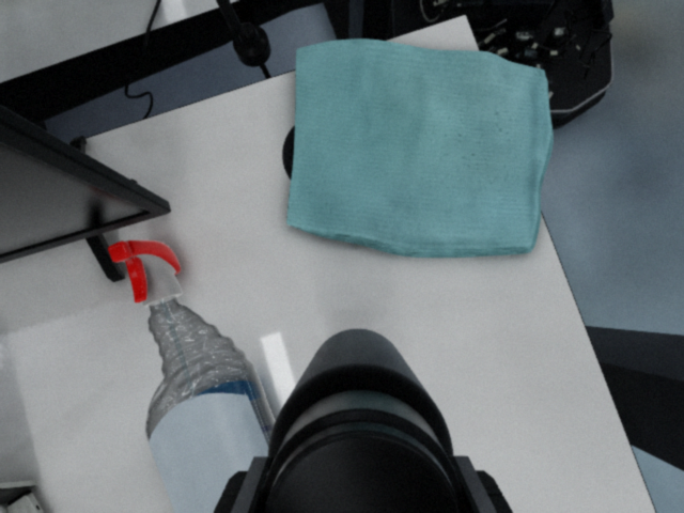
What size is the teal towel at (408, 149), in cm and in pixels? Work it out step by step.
Actual size ≈ 25.1 cm
Edges: (294, 137), (548, 165)
Apparent size = sqrt((548 - 294)^2 + (165 - 137)^2) = 256 px
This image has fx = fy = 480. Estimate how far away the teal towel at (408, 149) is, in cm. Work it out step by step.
Distance from the camera = focal length * actual size / apparent size = 480 * 25.1 / 256 = 47.1 cm
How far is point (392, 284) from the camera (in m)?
0.481
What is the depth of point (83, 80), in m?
0.729
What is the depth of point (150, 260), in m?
0.431
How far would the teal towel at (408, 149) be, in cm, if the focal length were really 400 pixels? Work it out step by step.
Distance from the camera = focal length * actual size / apparent size = 400 * 25.1 / 256 = 39.2 cm
